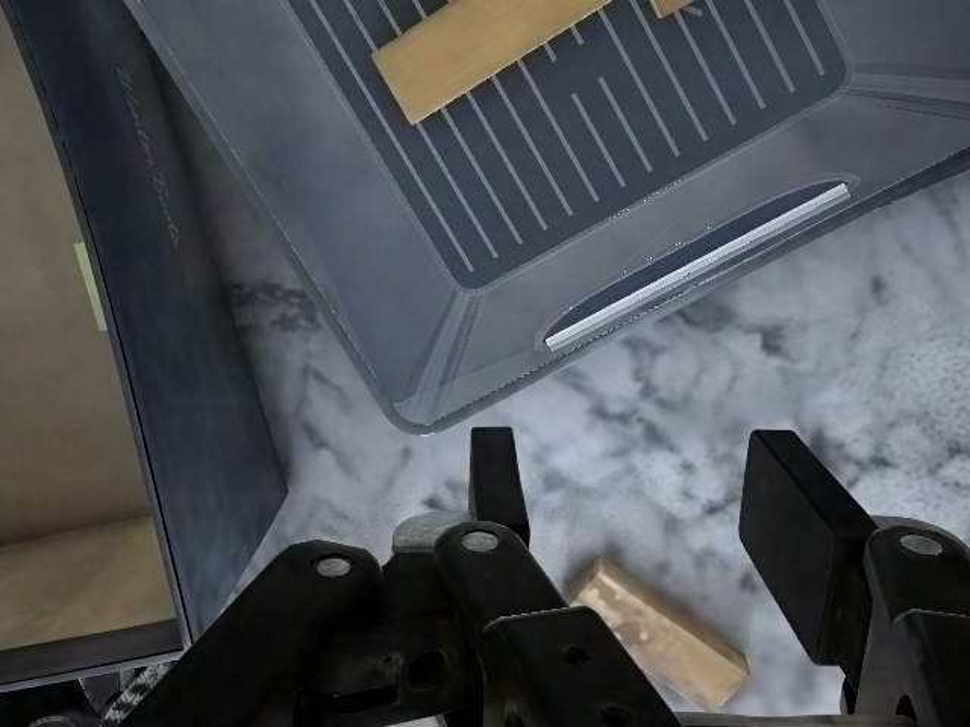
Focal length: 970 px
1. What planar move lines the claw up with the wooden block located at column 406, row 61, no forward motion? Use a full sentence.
To aim the arm at the wooden block located at column 406, row 61, jog it 4.2 centimeters to the left and 6.2 centimeters up.
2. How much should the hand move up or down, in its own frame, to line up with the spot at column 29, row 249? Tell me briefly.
It's 1.4 centimeters down.
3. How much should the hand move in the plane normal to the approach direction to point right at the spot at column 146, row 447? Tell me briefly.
Move 11.8 centimeters to the left and 4.6 centimeters down.
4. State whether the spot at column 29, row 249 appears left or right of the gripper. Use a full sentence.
For alignment with the spot at column 29, row 249, the direction of travel is left.
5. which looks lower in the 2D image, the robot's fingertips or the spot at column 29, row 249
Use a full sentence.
The robot's fingertips are lower in the 2D image.
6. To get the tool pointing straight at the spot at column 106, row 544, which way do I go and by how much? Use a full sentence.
For a straight-on approach to the spot at column 106, row 544, shift the end effector 16.8 centimeters to the left and 13.3 centimeters down.
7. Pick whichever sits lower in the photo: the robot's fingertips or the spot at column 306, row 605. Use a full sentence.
The spot at column 306, row 605 is lower in the photo.
